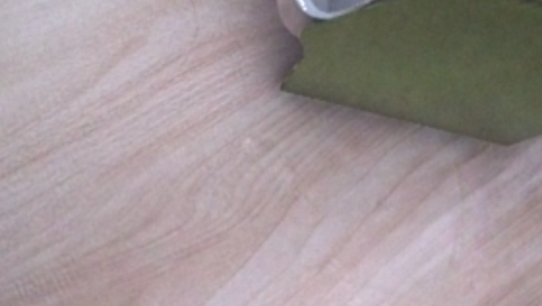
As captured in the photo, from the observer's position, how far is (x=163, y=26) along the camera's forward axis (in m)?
0.29

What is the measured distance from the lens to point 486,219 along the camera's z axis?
32.9 cm

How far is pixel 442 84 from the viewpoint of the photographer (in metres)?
0.27

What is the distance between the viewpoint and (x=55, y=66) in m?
0.27

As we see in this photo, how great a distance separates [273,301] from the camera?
279mm

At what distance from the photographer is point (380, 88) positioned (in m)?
0.28

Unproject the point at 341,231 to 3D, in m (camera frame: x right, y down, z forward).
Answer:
(0.035, 0.038, 0.298)

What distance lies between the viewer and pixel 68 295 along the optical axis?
252 mm

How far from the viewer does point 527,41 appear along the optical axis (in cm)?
22.4

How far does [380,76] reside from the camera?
26.9 centimetres

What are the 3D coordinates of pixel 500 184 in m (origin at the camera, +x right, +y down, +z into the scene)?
(0.127, 0.018, 0.337)
